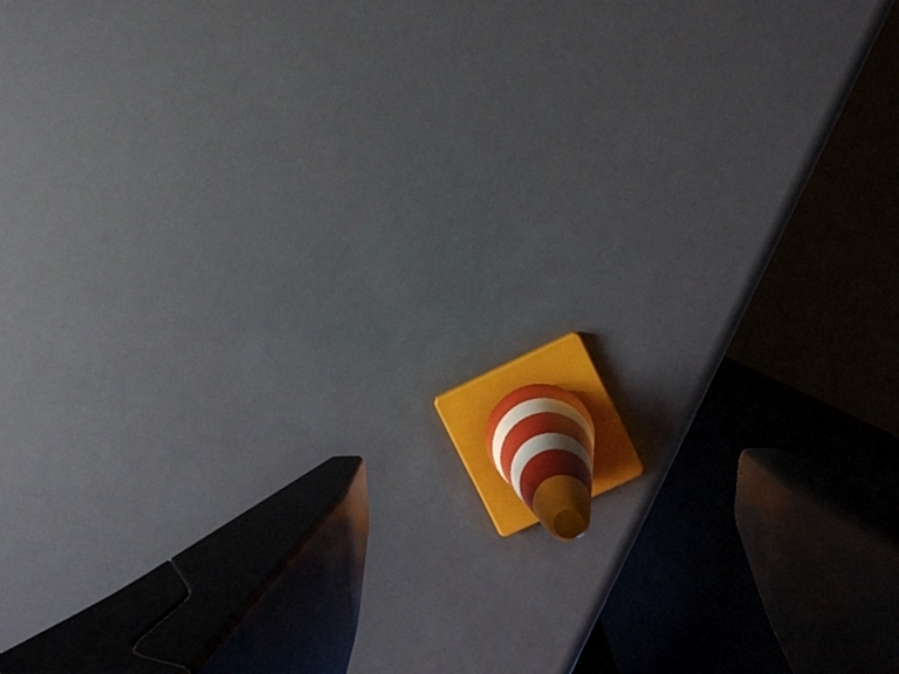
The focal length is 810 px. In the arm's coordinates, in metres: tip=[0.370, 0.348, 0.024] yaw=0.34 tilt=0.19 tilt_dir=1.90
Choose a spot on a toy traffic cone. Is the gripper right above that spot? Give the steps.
Toy traffic cone: at (554, 420)
Where the gripper would land: (529, 424)
Error right in the image ≈ 0.003 m
Error up in the image ≈ 0.004 m
Image right, in the arm's axes = (cos(yaw), sin(yaw)) = (cos(0.34), sin(0.34)) = (0.943, 0.333)
Image up, in the arm's axes = (-sin(yaw), cos(yaw)) = (-0.333, 0.943)
Move = error right · image right + error up · image up = 0.003 · (0.943, 0.333) + 0.004 · (-0.333, 0.943) = (0.001, 0.005) m
New position = tip + move = (0.370, 0.348) + (0.001, 0.005) = (0.371, 0.353) m
Length of the move = √(0.001² + 0.005²) = 0.005 m
Lined up (within 0.02 m)? 0.005 < 0.02, so yes
